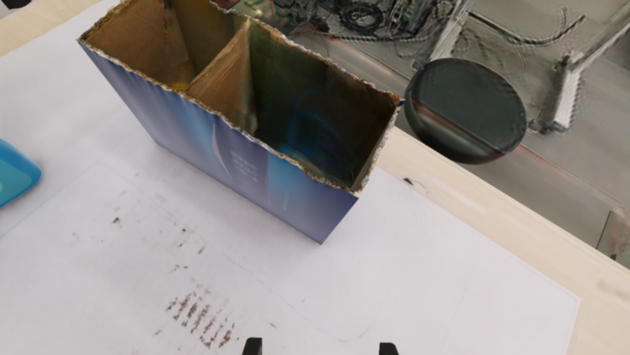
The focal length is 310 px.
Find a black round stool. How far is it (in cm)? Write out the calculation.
Pixel: (475, 127)
Opposite edges: (411, 78), (519, 143)
Size in pixels = √((519 − 411)² + (143 − 78)²) = 126 px
Real size ≈ 30.6 cm
Depth = focal length × real size / size in pixels = 310 × 30.6 / 126 = 75.3 cm
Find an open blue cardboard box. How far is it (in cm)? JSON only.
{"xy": [280, 125], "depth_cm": 37.6}
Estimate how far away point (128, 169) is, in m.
0.373
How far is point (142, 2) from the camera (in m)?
0.275
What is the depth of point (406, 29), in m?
1.463
